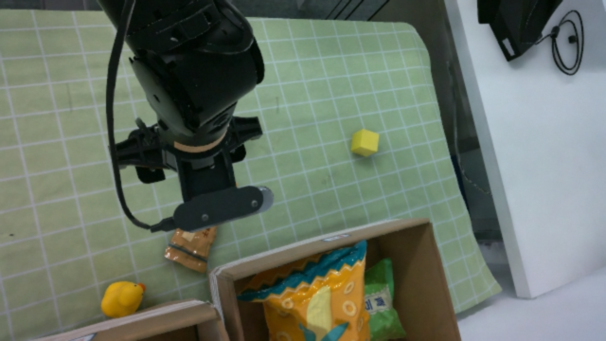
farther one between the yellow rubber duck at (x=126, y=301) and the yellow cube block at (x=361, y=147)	yellow cube block
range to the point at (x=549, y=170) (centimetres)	88
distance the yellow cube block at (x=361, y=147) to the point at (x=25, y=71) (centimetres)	50
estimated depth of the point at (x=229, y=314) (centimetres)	44
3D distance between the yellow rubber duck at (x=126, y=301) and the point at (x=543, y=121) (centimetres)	93
